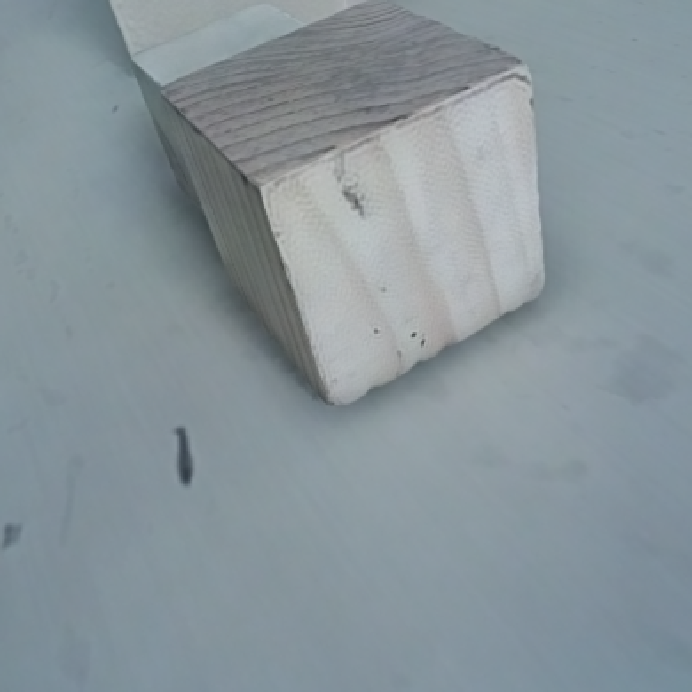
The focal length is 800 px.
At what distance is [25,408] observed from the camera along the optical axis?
166 millimetres

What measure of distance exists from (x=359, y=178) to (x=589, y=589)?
0.221ft

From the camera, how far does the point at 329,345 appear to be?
0.135 metres

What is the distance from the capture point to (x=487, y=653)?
111 millimetres

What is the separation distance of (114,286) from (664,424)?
12.6 cm

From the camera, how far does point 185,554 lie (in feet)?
0.434

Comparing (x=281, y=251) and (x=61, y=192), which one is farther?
(x=61, y=192)

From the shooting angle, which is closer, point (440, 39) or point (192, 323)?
point (440, 39)

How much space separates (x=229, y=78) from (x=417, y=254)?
0.048 metres

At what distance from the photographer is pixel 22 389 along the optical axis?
0.170m

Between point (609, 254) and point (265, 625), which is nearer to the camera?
point (265, 625)

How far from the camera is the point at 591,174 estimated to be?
0.184 metres

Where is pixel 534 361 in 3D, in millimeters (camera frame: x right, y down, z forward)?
(34, 3, 146)

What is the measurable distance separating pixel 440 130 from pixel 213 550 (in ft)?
0.250

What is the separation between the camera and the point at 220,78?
142 millimetres

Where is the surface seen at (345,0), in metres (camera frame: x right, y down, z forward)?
(0.000, -0.110, 0.245)

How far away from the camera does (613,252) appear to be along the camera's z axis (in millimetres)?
163
